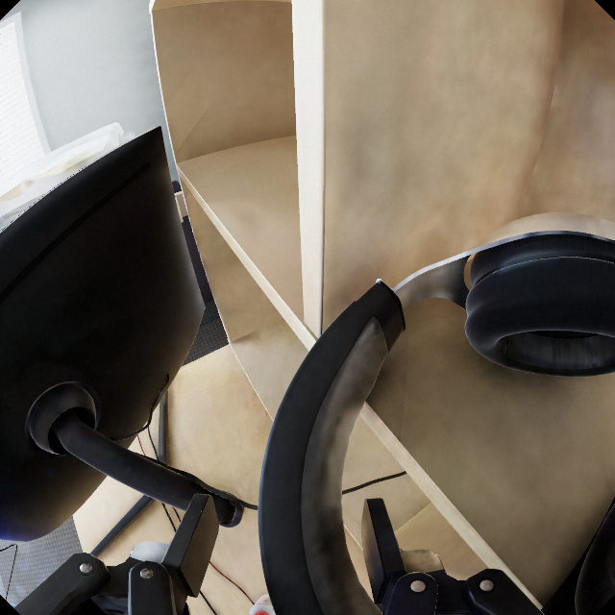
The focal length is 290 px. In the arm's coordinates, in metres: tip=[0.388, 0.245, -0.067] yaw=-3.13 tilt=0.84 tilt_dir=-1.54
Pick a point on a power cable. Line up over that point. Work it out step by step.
Power cable: pixel (256, 507)
Spot straight below the gripper: (289, 510)
Error right in the picture ~ -0.056 m
Error up in the picture ~ 0.012 m
Picture right, in the arm's axes = (cos(yaw), sin(yaw)) = (cos(-3.13), sin(-3.13)) = (-1.000, -0.012)
Picture up, in the arm's axes = (-sin(yaw), cos(yaw)) = (0.012, -1.000)
Move = error right * picture right + error up * picture up = -0.056 * (-1.000, -0.012) + 0.012 * (0.012, -1.000) = (0.056, -0.011) m
Goal = tip + move = (0.388, 0.245) + (0.056, -0.011) = (0.444, 0.234) m
Length of the move = sqrt(0.056**2 + (-0.011)**2) = 0.057 m
Already lined up (within 0.02 m)? 0.057 >= 0.02, so no
